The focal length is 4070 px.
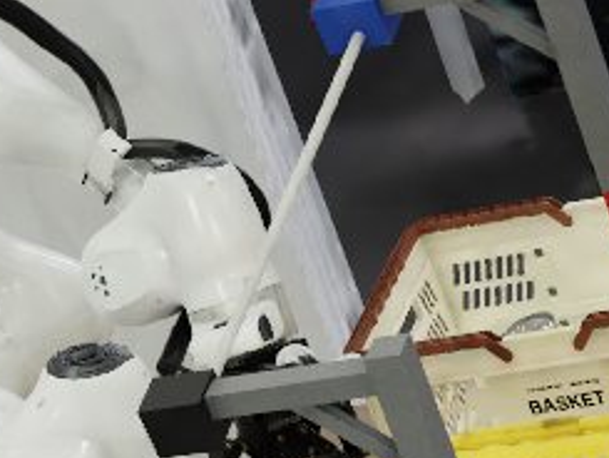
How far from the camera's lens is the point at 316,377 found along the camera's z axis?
287.7cm

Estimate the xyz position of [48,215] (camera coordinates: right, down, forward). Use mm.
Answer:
(-316, -17, 5024)

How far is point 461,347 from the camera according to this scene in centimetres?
365.1

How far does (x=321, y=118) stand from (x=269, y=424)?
1.416 feet

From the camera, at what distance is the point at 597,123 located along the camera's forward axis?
3.31 metres

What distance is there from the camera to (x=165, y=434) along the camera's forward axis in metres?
2.92

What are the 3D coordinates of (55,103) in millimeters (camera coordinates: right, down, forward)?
(-226, -114, 3703)

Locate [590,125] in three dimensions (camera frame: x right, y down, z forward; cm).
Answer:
(23.2, -8.4, 331.5)

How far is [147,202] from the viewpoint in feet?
11.73

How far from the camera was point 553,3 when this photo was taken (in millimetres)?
3267

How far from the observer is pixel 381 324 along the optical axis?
377.7 centimetres

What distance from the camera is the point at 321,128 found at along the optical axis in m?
3.22

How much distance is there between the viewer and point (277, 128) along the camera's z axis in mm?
4949

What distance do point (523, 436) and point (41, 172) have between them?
160.2 centimetres
